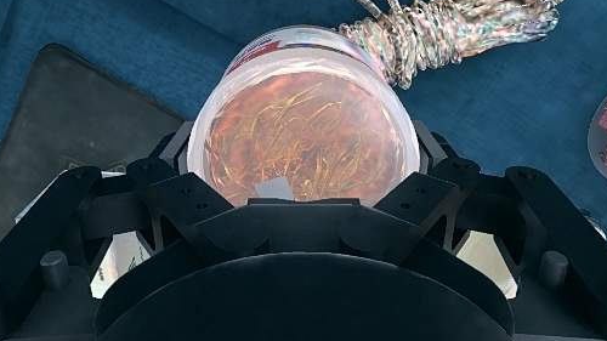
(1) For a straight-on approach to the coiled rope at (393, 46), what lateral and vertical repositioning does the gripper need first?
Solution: 5.4 centimetres right, then 2.3 centimetres up
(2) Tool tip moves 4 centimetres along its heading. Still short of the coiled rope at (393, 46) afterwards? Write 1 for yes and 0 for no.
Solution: 1
